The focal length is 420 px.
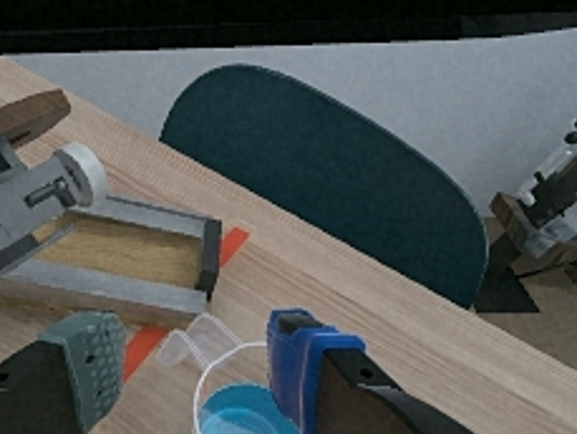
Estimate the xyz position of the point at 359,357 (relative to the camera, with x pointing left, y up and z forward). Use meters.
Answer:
(-0.014, -0.031, 0.089)

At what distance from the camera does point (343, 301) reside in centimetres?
41.9

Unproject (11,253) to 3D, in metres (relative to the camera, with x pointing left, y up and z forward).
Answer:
(0.145, -0.021, 0.196)

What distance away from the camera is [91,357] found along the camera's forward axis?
93 millimetres

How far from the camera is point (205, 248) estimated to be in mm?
345

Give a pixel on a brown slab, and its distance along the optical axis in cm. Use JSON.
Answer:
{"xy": [8, 124], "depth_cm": 18.4}

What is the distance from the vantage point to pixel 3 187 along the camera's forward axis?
0.174 m

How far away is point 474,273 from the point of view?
1.635 feet

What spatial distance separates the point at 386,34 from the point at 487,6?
1.5cm

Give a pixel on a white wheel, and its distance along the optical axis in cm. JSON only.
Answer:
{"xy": [89, 172], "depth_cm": 20.5}

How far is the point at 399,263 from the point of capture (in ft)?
1.846

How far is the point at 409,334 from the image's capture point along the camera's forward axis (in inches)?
16.36

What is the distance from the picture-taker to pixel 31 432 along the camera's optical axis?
0.073 metres
